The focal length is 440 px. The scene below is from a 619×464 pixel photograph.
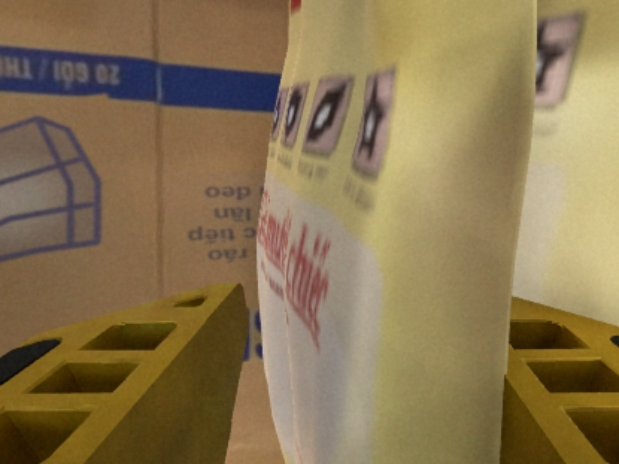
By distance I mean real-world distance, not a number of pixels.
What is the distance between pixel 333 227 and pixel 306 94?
4.8 centimetres

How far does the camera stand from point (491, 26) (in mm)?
51

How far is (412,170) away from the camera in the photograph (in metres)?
0.062

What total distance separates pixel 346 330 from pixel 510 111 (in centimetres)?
4.3

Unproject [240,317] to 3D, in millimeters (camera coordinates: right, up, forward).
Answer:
(-14, -18, 99)

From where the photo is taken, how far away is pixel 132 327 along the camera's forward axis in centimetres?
8.0

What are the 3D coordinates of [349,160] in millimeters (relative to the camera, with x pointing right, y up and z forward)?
(8, 14, 86)

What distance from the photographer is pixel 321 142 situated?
0.325 ft

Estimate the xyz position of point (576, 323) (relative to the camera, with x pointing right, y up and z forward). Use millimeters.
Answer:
(44, -15, 69)

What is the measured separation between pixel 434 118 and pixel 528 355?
3.6 centimetres

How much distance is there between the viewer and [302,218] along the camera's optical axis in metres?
0.103

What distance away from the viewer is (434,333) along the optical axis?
0.202ft

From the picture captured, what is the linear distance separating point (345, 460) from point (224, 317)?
0.111 feet

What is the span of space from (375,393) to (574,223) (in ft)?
0.150

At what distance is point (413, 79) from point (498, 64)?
0.044 feet

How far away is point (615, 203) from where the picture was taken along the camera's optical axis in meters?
0.070

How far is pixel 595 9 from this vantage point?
73 millimetres

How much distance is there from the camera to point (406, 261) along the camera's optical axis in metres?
0.062
